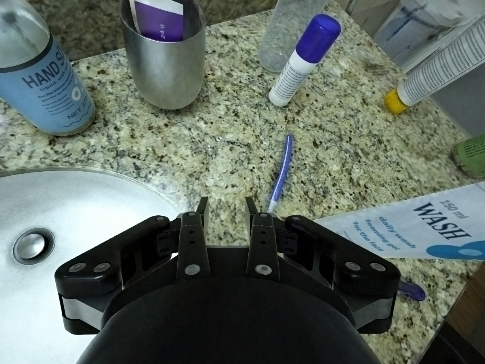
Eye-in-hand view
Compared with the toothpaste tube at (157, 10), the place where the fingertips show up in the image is lower.
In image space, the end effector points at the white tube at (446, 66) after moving up.
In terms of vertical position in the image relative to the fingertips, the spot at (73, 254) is further down.
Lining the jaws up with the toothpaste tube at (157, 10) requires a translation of 5 centimeters left and 16 centimeters up.
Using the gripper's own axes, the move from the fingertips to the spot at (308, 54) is 10 centimeters right, 15 centimeters up and 10 centimeters forward.
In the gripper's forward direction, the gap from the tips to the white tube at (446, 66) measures 15 centimeters.
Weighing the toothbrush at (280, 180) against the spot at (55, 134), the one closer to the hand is the toothbrush at (280, 180).
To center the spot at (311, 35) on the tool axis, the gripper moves 9 centimeters right and 17 centimeters up.
